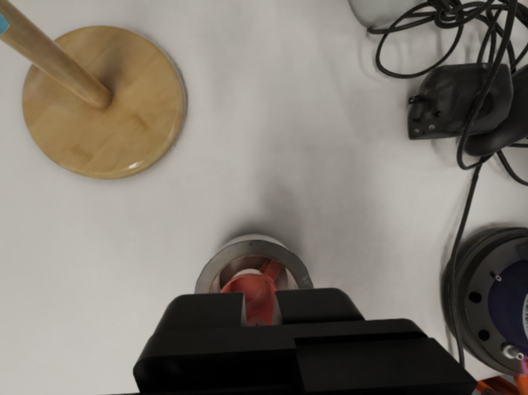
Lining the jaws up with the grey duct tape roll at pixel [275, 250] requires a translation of one inch to the right and two inches up.
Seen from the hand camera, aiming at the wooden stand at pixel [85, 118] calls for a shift up.
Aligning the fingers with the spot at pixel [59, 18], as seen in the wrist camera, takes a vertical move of eleven inches up.
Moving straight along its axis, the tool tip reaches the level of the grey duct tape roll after one inch.
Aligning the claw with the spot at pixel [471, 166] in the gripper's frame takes nine inches to the right and five inches up.
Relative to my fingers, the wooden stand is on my left.
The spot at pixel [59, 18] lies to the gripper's left.
